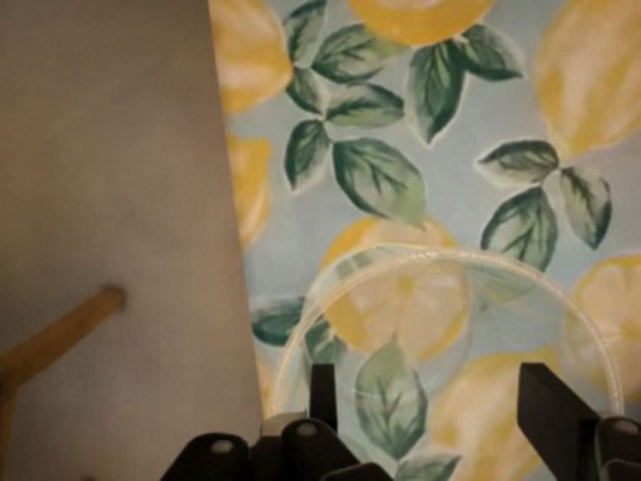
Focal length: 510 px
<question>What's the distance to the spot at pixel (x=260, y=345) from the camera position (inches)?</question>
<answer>The camera is 10 in from the spot at pixel (x=260, y=345).</answer>
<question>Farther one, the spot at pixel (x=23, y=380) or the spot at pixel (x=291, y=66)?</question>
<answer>The spot at pixel (x=23, y=380).</answer>
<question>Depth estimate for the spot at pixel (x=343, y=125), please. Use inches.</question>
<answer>I'd estimate 10 in.</answer>
